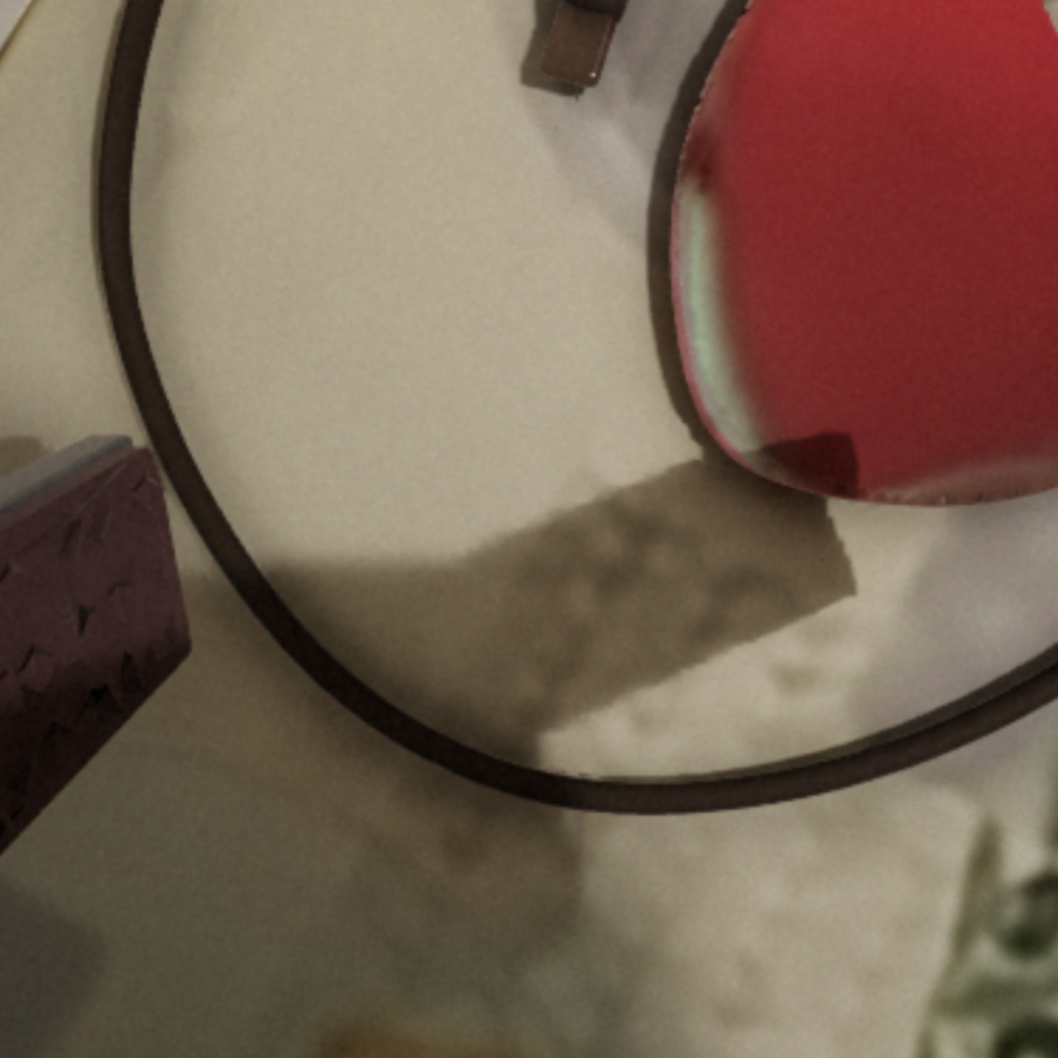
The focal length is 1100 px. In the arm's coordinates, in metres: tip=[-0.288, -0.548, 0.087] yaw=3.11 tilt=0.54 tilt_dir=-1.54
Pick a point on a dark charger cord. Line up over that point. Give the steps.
Dark charger cord: at (232, 565)
Spot straight below the gripper: (693, 612)
Offset right in the picture ≈ -0.058 m
Offset up in the picture ≈ 0.006 m
Picture right, in the arm's axes = (cos(yaw), sin(yaw)) = (cos(3.11), sin(3.11)) = (-1.000, 0.032)
Picture up, in the arm's axes = (-sin(yaw), cos(yaw)) = (-0.032, -1.000)
Move = offset right × picture right + offset up × picture up = -0.058 × (-1.000, 0.032) + 0.006 × (-0.032, -1.000) = (0.058, -0.008) m
Target = tip + move = (-0.288, -0.548) + (0.058, -0.008) = (-0.230, -0.556) m
Distance to move = √(0.058² + (-0.008)²) = 0.059 m
Lined up already (within 0.02 m)? 0.059 ≥ 0.02, so no
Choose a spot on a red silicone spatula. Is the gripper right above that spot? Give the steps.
Red silicone spatula: at (805, 198)
Spot straight below the gripper: (693, 612)
Offset right in the picture ≈ 0.014 m
Offset up in the picture ≈ 0.051 m
Picture right, in the arm's axes = (cos(yaw), sin(yaw)) = (cos(3.11), sin(3.11)) = (-1.000, 0.032)
Picture up, in the arm's axes = (-sin(yaw), cos(yaw)) = (-0.032, -1.000)
Move = offset right × picture right + offset up × picture up = 0.014 × (-1.000, 0.032) + 0.051 × (-0.032, -1.000) = (-0.016, -0.051) m
Target = tip + move = (-0.288, -0.548) + (-0.016, -0.051) = (-0.304, -0.599) m
Distance to move = √((-0.016)² + (-0.051)²) = 0.053 m
Lined up (within 0.02 m)? 0.053 ≥ 0.02, so no
